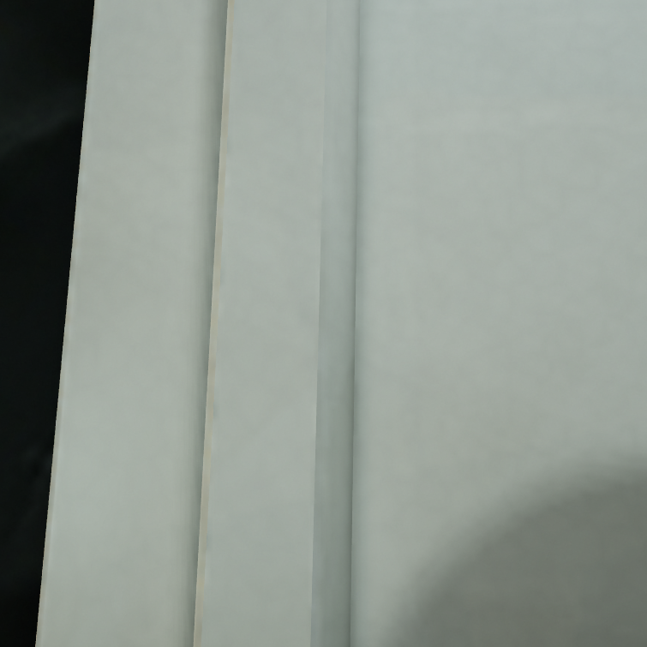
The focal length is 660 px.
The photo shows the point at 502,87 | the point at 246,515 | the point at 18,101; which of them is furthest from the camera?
the point at 18,101

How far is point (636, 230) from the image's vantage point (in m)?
0.09

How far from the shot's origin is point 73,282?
8.5 cm

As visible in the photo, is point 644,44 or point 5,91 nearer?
point 644,44

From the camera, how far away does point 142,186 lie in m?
0.09

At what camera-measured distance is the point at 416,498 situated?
0.08 m

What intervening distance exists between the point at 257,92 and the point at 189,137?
1.2cm

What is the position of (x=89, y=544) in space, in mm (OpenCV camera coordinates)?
(-29, 27, 79)

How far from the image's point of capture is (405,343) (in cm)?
8.6

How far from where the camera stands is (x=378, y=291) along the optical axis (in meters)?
0.09

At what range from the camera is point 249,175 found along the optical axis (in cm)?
8.2

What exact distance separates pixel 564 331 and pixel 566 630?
0.04 m

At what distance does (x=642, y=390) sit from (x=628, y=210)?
0.02m

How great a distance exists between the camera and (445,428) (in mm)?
84

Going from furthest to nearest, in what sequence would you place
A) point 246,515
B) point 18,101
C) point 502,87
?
point 18,101, point 502,87, point 246,515

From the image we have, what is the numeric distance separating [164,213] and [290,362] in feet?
0.09

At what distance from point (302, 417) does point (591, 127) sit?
0.189ft

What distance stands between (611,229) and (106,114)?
0.231ft

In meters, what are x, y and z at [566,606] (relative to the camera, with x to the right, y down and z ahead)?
(0.030, 0.035, 0.080)

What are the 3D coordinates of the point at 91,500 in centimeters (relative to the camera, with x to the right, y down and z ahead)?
(-2.9, 2.2, 8.0)

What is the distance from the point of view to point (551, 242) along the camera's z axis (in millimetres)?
90

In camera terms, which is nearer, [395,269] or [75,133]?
[395,269]

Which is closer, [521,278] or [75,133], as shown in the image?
[521,278]
